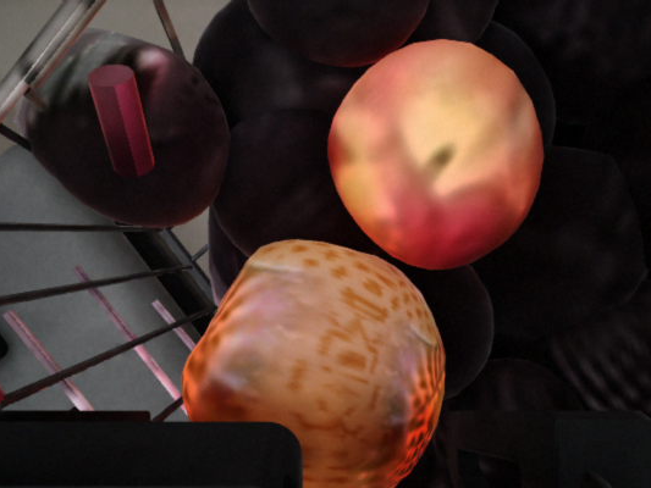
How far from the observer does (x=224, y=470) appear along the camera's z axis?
8.4 centimetres

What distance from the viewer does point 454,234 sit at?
189 mm

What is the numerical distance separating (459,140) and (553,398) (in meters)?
0.118

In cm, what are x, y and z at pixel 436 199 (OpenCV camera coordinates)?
(3.5, -1.4, 18.5)

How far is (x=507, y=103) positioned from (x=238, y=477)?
5.74 inches

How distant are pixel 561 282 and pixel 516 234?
2.7 centimetres

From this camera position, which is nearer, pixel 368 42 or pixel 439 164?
pixel 439 164

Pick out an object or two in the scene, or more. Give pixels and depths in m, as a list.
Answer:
- red apple (452, 176): 0.183 m

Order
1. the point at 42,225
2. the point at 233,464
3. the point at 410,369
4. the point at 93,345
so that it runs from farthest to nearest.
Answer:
the point at 93,345
the point at 42,225
the point at 410,369
the point at 233,464

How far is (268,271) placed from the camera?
0.182m

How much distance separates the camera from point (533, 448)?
0.361 feet

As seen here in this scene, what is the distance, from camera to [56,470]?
0.295 feet

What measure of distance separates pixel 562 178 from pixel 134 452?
215 millimetres

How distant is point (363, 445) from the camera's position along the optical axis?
0.165 metres

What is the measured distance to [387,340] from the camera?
0.560ft

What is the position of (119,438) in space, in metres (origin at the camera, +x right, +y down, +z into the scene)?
(-0.033, 0.031, 0.096)

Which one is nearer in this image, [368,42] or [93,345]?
[368,42]

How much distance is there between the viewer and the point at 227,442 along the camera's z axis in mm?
93
